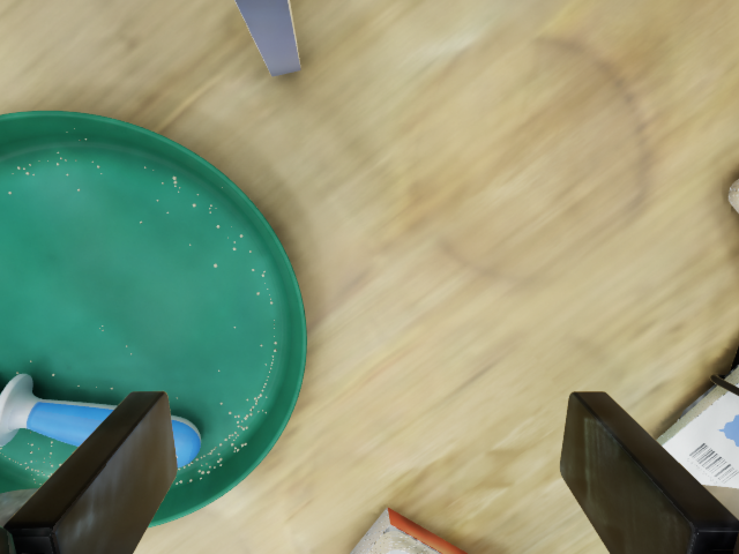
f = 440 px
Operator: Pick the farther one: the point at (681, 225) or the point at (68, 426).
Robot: point at (681, 225)
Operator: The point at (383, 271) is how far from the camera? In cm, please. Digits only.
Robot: 21.4
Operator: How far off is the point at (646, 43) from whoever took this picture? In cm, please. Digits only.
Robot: 20.3
